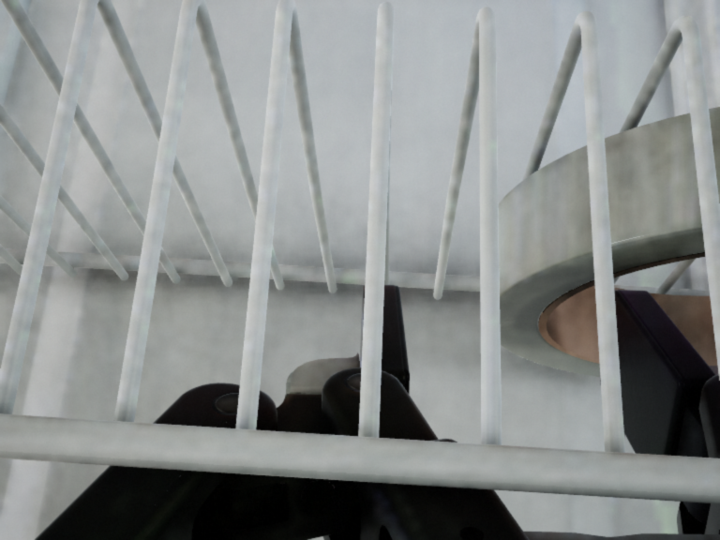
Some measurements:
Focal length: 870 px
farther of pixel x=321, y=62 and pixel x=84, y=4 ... pixel x=321, y=62
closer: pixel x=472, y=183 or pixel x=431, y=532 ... pixel x=431, y=532
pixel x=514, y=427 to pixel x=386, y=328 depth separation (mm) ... 68
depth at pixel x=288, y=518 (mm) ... 121
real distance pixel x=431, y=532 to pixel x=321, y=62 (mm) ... 191
